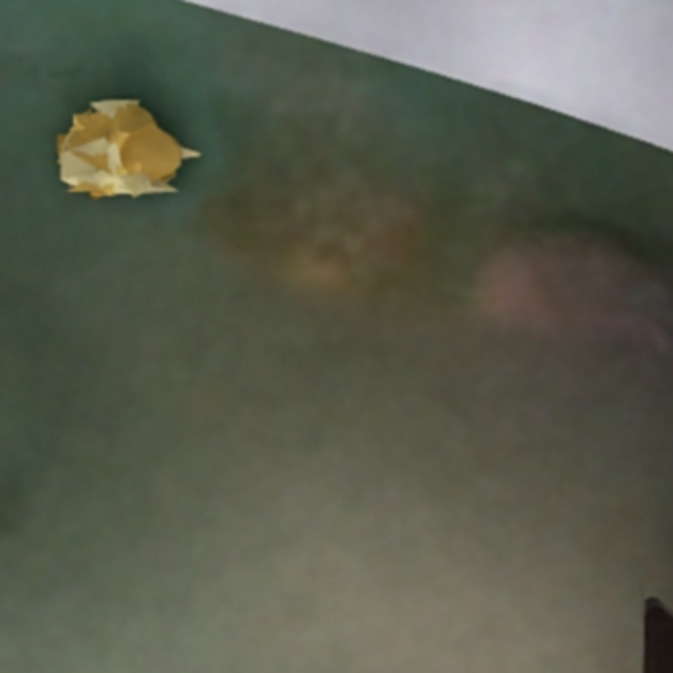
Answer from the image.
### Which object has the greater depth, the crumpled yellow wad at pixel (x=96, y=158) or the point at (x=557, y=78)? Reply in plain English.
The farther one is the crumpled yellow wad at pixel (x=96, y=158).

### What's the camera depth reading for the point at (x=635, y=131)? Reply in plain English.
Maybe 22.5cm.

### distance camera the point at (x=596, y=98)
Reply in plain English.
22.4cm, roughly.

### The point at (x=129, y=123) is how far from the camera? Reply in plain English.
About 67.9cm from the camera.

